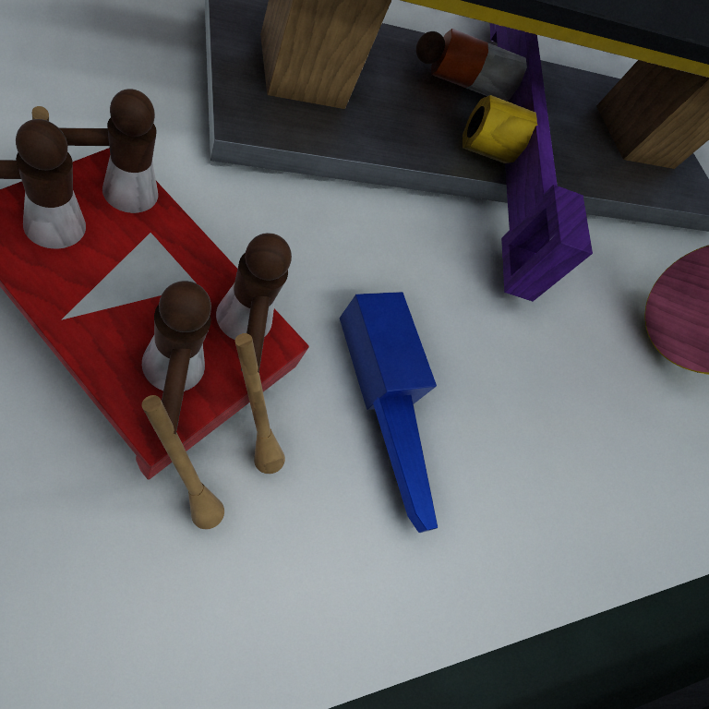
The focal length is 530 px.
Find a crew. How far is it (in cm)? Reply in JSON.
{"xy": [108, 246], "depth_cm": 10.8}
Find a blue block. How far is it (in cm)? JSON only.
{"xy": [376, 335], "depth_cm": 13.0}
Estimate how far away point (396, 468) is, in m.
0.122
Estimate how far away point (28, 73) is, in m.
0.155
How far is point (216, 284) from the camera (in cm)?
11.1
